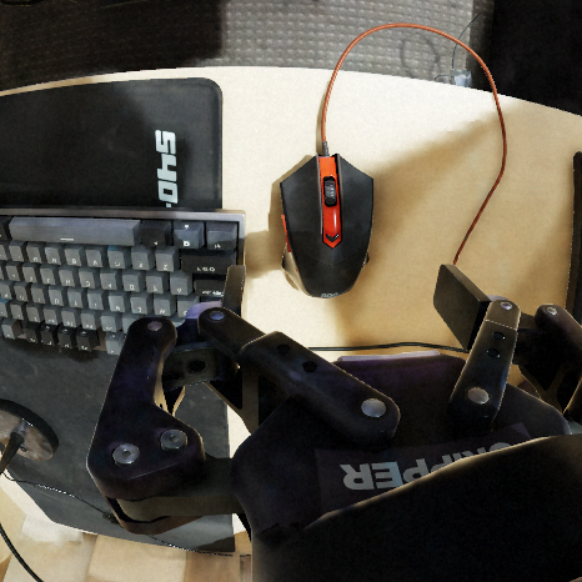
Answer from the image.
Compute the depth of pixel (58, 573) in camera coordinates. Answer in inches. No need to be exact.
Close to 21 inches.

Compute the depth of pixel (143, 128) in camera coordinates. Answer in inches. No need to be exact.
Close to 9 inches.

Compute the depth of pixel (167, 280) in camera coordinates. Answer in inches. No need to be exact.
Close to 11 inches.

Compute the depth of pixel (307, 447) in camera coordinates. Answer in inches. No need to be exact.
Close to 3 inches.

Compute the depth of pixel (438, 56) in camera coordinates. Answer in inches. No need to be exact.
Close to 33 inches.

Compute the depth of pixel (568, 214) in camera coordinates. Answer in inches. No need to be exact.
Close to 12 inches.

